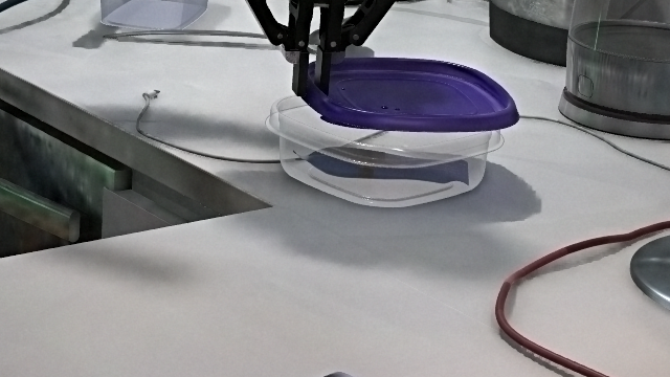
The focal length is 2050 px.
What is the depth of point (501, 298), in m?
1.405
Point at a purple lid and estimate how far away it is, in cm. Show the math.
Location: (388, 80)
Edge pixels: (306, 91), (511, 98)
Span in the image = sqrt((511 - 306)^2 + (98 - 91)^2) = 205 px
Actual span ≈ 16.8 cm
Depth = focal length * actual span / span in the image = 2050 * 16.8 / 205 = 168.0 cm
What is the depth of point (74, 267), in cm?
143.1
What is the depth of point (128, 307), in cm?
136.9
